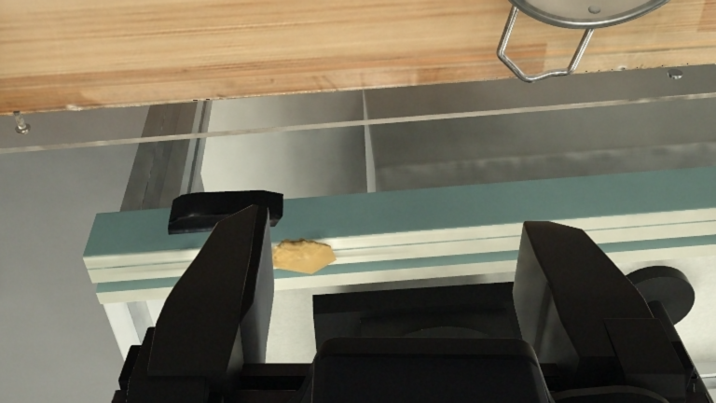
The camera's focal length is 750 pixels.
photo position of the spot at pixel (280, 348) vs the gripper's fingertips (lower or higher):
lower
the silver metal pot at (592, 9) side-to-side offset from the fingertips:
3.3 inches to the right
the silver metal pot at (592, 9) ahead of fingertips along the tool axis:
6.2 inches
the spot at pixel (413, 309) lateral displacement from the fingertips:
0.9 inches to the right
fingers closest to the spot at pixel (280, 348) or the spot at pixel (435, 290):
the spot at pixel (435, 290)
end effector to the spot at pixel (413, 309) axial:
7.7 inches
